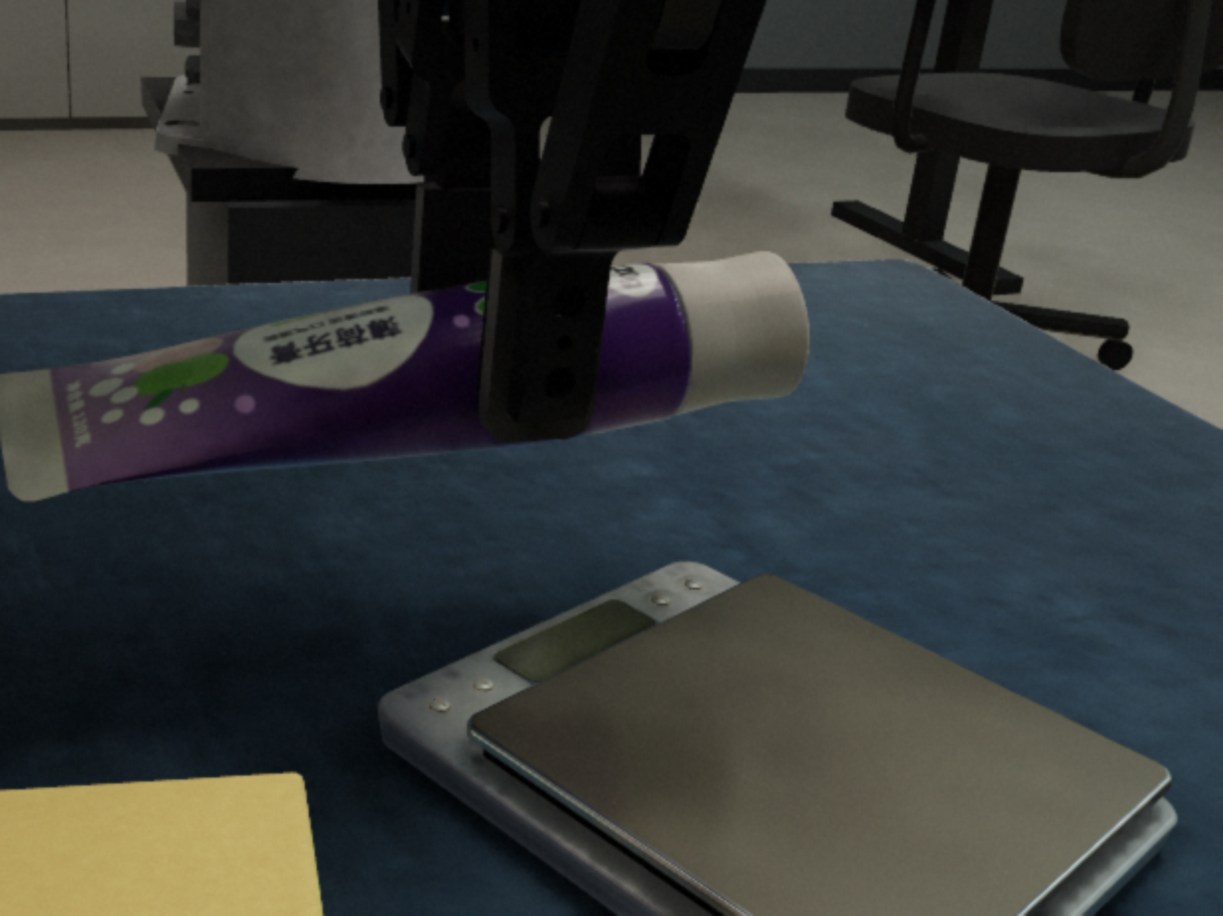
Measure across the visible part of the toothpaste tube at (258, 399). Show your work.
Actual size ≈ 9.1 cm
Edges: (0, 440), (478, 366)
Size in pixels = √((478 − 0)² + (440 − 366)²) = 484 px
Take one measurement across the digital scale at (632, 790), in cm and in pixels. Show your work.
Actual size ≈ 14.4 cm
Edges: (382, 738), (1110, 738)
Size in pixels = 1110 − 382 = 728 px
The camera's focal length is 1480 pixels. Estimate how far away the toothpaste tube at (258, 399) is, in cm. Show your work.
Depth = focal length × actual size ÷ size in pixels = 1480 × 9.1 ÷ 484 = 27.8 cm
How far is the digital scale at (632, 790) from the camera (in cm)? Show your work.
Depth = focal length × actual size ÷ size in pixels = 1480 × 14.4 ÷ 728 = 29.3 cm
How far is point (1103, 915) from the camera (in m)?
0.271
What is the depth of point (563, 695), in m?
0.293
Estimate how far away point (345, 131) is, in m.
0.666
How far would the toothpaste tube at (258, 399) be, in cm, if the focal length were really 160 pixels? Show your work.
Depth = focal length × actual size ÷ size in pixels = 160 × 9.1 ÷ 484 = 3.0 cm
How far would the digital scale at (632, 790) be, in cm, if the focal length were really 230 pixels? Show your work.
Depth = focal length × actual size ÷ size in pixels = 230 × 14.4 ÷ 728 = 4.5 cm
